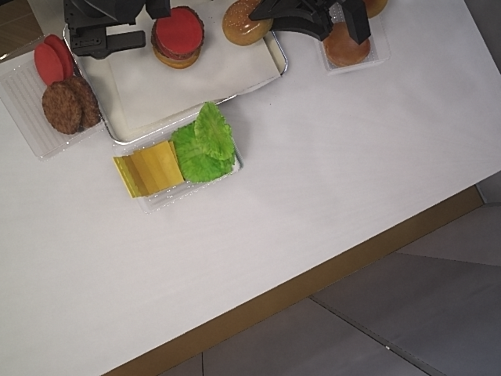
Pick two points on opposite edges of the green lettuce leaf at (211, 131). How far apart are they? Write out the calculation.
Actual span ≈ 10.1 cm
Endpoints: (199, 112), (228, 158)
Span in pixels = √((228 − 199)² + (158 − 112)²) = 54 px
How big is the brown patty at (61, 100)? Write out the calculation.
Actual span ≈ 9.5 cm
Endpoints: (61, 80), (61, 132)
Span in pixels = 132 − 80 = 52 px
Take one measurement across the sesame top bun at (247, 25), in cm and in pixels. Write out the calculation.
Actual span ≈ 8.2 cm
Endpoints: (233, 3), (257, 41)
Span in pixels = √((257 − 233)² + (41 − 3)²) = 45 px
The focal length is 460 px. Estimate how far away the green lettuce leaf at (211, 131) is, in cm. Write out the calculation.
Distance = focal length × actual span / span in pixels = 460 × 10.1 / 54 = 86.0 cm
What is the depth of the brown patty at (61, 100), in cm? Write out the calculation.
Distance = focal length × actual span / span in pixels = 460 × 9.5 / 52 = 84.0 cm
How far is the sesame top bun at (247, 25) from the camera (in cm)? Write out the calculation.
Distance = focal length × actual span / span in pixels = 460 × 8.2 / 45 = 83.8 cm
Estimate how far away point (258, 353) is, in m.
1.344
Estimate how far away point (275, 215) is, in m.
0.889
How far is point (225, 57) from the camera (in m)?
0.895
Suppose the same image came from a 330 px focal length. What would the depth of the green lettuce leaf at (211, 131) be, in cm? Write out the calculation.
Distance = focal length × actual span / span in pixels = 330 × 10.1 / 54 = 61.7 cm
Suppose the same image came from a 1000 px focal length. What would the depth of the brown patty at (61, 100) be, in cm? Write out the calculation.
Distance = focal length × actual span / span in pixels = 1000 × 9.5 / 52 = 182.7 cm
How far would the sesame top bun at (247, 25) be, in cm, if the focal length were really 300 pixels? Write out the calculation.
Distance = focal length × actual span / span in pixels = 300 × 8.2 / 45 = 54.7 cm
